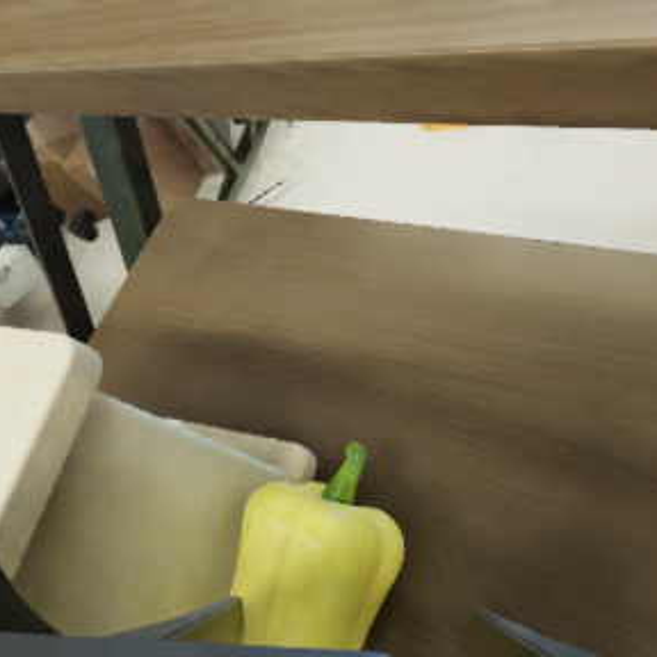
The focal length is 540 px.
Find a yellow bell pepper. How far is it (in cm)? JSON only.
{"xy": [299, 539], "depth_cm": 14.6}
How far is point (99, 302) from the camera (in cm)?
137.5
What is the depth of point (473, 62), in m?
0.085
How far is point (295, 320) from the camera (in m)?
0.237
